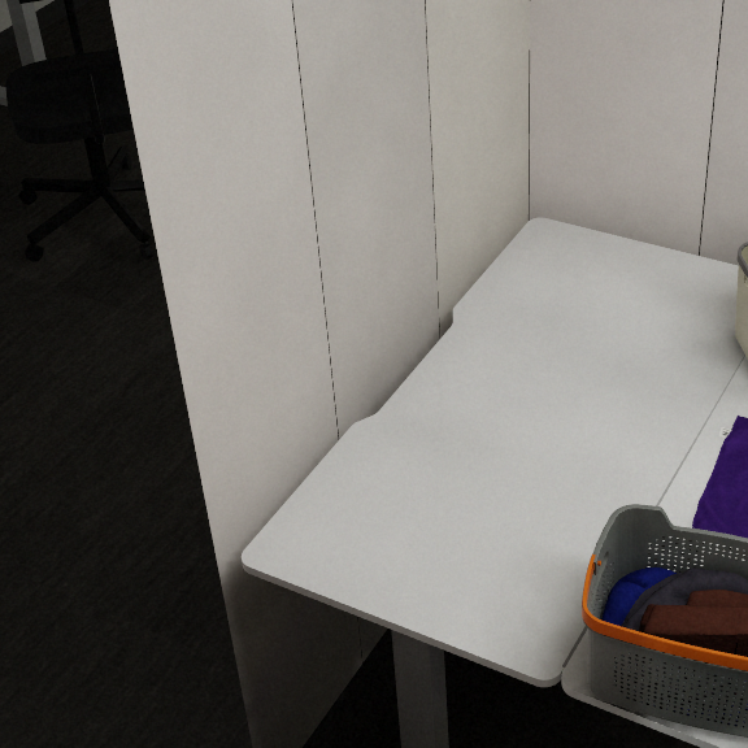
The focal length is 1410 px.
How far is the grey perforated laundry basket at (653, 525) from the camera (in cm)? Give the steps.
Physical span ≈ 30.0 cm
Edge pixels: (692, 726), (730, 535)
Span in pixels = √((730 - 692)² + (726 - 535)²) = 195 px
Distance = focal length × physical span / span in pixels = 1410 × 30.0 / 195 = 216.9 cm
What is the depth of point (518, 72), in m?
2.963
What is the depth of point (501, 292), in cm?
298.6
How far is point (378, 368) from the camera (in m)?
2.788
